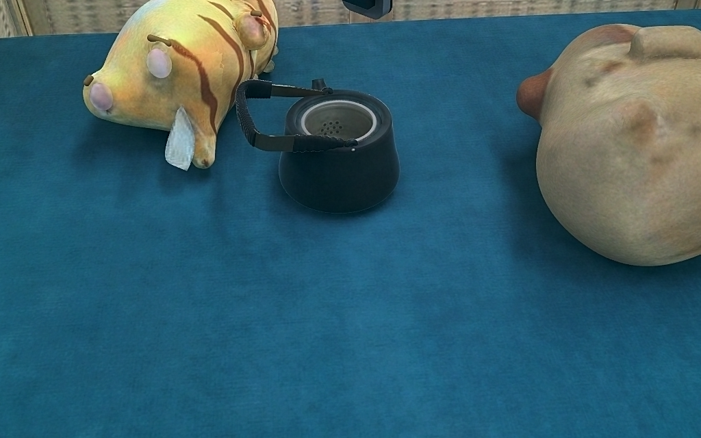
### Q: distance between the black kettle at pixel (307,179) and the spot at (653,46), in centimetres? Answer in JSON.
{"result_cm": 25.4}

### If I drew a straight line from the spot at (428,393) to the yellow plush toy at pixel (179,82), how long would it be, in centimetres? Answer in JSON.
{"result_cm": 30.7}

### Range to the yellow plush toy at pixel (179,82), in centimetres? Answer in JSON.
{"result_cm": 58.9}

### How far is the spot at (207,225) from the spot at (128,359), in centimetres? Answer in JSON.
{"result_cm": 12.8}

